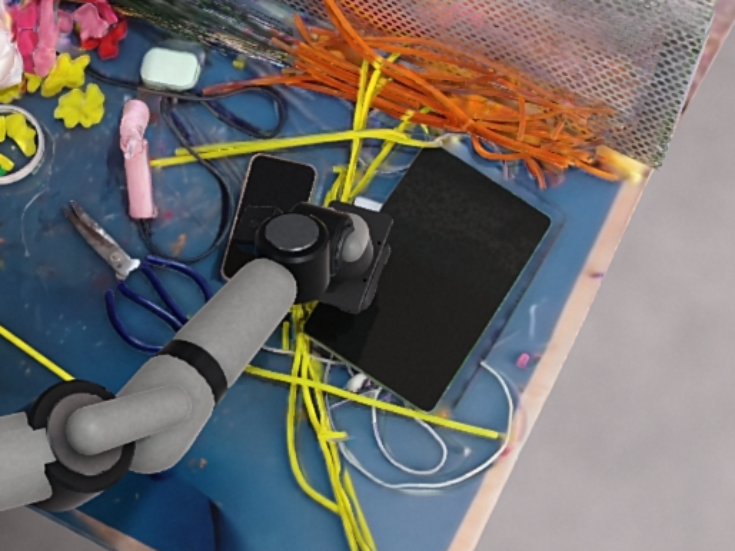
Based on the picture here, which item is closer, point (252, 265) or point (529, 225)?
point (252, 265)

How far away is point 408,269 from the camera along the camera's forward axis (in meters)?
1.789

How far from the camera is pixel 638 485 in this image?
2.598 m

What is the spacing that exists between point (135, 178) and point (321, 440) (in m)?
0.335

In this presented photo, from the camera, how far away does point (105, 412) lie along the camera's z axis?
4.251 ft

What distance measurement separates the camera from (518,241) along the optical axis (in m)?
1.810

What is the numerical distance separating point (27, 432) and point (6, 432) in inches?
0.64

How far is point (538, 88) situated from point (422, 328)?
0.914 ft

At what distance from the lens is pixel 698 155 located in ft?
9.192

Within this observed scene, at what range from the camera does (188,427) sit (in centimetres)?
136.3

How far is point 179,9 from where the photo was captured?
1.897m

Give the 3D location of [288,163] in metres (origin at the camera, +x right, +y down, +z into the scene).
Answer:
(-0.084, -0.118, 1.840)

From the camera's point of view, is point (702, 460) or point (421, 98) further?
point (702, 460)

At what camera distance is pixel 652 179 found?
2.785 meters

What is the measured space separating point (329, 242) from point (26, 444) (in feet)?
1.212

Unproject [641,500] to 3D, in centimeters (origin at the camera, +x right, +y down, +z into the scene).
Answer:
(40.0, 32.8, 259.0)

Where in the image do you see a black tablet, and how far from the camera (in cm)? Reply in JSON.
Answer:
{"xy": [436, 314], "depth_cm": 177.3}
